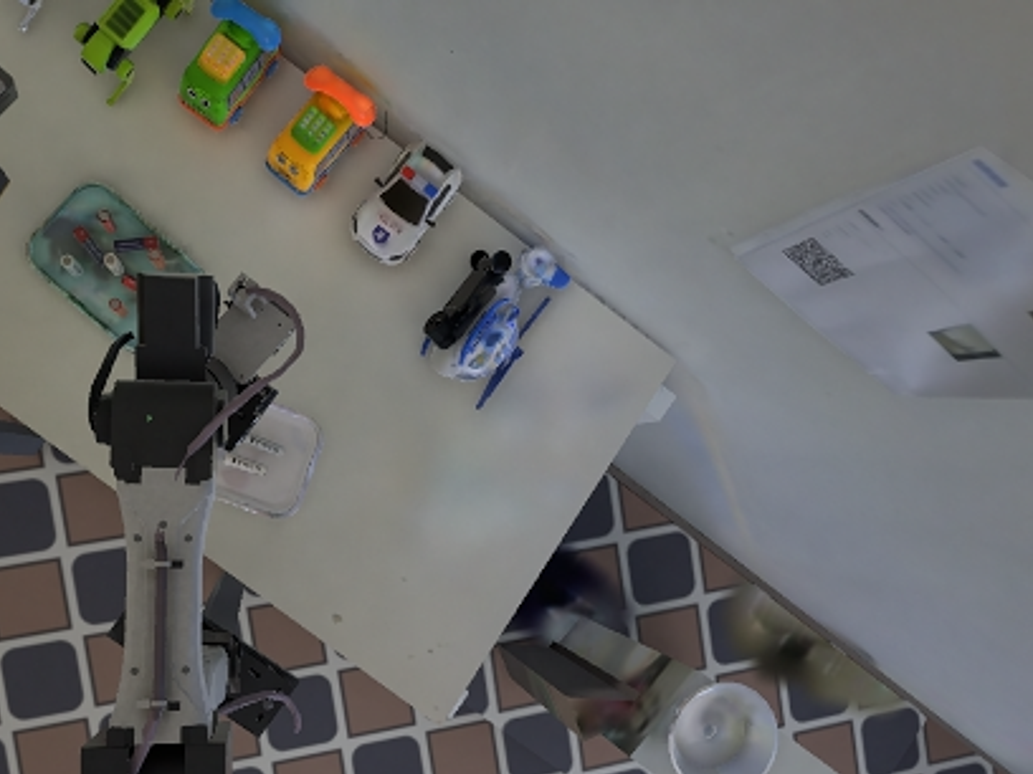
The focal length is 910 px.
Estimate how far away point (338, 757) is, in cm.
182.5
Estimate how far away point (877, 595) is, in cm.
146.2
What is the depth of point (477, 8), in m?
0.740
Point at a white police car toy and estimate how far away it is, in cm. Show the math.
Pixel: (383, 236)
Edge pixels: (369, 252), (440, 151)
Span in the image = sqrt((440 - 369)^2 + (252 - 151)^2) = 123 px
True span ≈ 13.7 cm
Distance = focal length * true span / span in the image = 910 * 13.7 / 123 = 101.4 cm
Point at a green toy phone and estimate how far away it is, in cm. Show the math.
Pixel: (226, 64)
Edge pixels: (207, 125), (255, 10)
Span in the image = sqrt((255 - 207)^2 + (125 - 10)^2) = 125 px
True span ≈ 13.3 cm
Distance = focal length * true span / span in the image = 910 * 13.3 / 125 = 96.8 cm
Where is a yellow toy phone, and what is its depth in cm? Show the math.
Pixel: (345, 122)
Edge pixels: (281, 180), (350, 86)
Span in the image = sqrt((350 - 281)^2 + (180 - 86)^2) = 117 px
True span ≈ 13.0 cm
Distance = focal length * true span / span in the image = 910 * 13.0 / 117 = 101.1 cm
